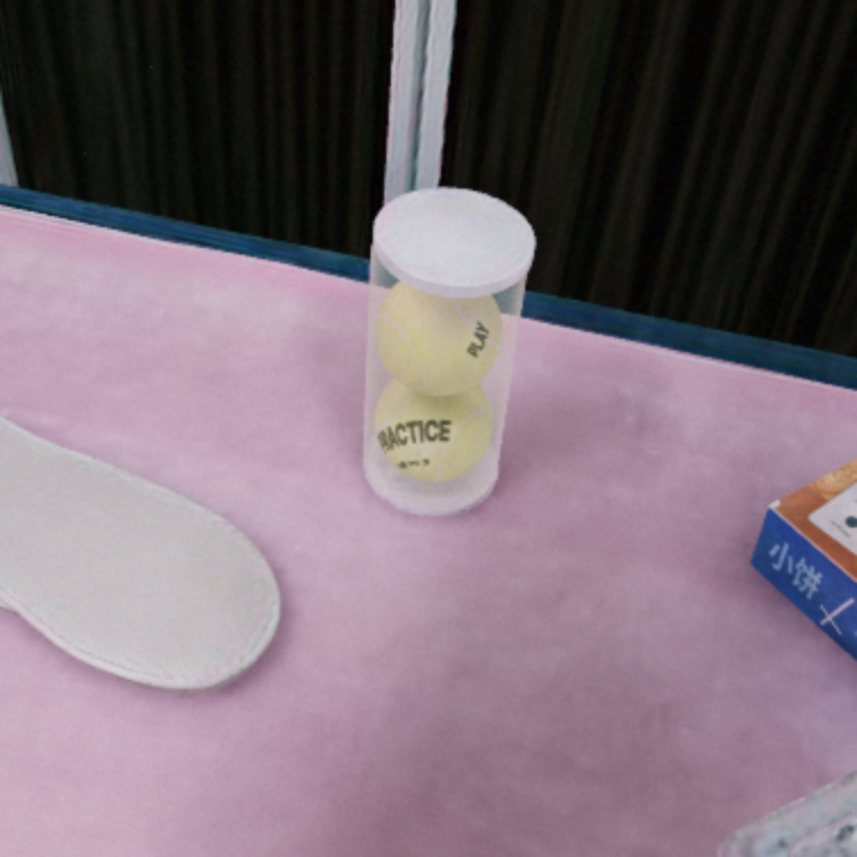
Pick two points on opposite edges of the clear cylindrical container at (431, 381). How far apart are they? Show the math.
Actual size: about 7.4 cm
Endpoints: (366, 372), (509, 393)
Apparent size = sqrt((509 - 366)^2 + (393 - 372)^2) = 145 px
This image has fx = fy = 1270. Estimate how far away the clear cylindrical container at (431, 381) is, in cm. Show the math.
Distance = focal length * actual size / apparent size = 1270 * 7.4 / 145 = 64.8 cm
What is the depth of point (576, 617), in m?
0.662
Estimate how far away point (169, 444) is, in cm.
71.9
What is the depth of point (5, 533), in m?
0.655
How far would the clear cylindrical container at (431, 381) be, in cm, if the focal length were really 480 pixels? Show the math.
Distance = focal length * actual size / apparent size = 480 * 7.4 / 145 = 24.5 cm
